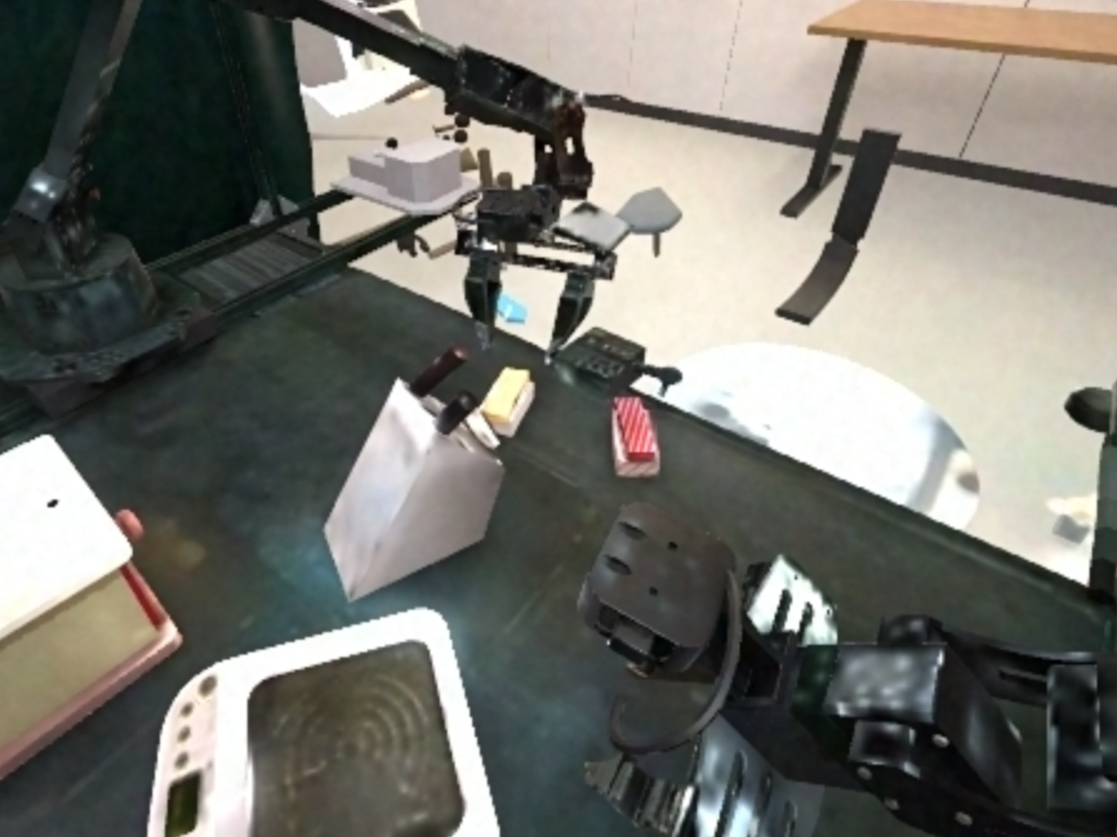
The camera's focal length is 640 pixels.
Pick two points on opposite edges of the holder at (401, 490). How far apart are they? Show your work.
True size ≈ 11.7 cm
Opposite edges: (349, 472), (481, 538)
Size in the image = sqrt((481 - 349)^2 + (538 - 472)^2) = 148 px
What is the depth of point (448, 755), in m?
0.362
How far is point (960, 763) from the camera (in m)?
0.193
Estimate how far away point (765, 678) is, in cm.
23.3
